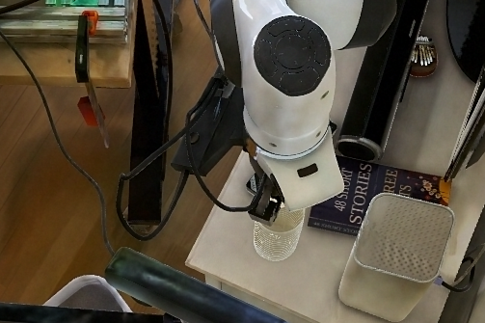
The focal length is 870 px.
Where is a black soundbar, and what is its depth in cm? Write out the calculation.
Position in the image: (392, 67)
Endpoints: (359, 69), (406, 84)
Size in pixels = sqrt((406 - 359)**2 + (84 - 69)**2) = 49 px
Real size ~ 7.3 cm
Distance = focal length * real size / size in pixels = 870 * 7.3 / 49 = 129.6 cm
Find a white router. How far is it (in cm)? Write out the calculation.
Position in the image: (411, 239)
Endpoints: (356, 240), (440, 271)
Size in pixels = sqrt((440 - 356)**2 + (271 - 240)**2) = 90 px
Real size ~ 10.7 cm
Distance = focal length * real size / size in pixels = 870 * 10.7 / 90 = 103.4 cm
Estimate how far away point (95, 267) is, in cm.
191.5
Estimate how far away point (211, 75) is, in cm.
207.3
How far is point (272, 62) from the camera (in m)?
0.76
